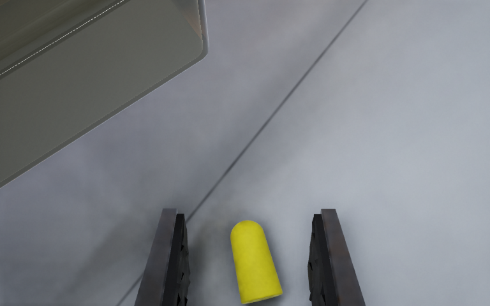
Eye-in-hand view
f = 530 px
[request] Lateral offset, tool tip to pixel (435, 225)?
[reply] right 60 millimeters
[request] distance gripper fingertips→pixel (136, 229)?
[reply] 40 millimeters
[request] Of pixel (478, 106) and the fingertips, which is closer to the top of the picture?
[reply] pixel (478, 106)
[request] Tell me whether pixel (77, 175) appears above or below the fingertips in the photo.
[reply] above
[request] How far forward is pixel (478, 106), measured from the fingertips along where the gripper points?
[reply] 47 millimeters
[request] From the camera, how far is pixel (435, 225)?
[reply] 168 millimeters
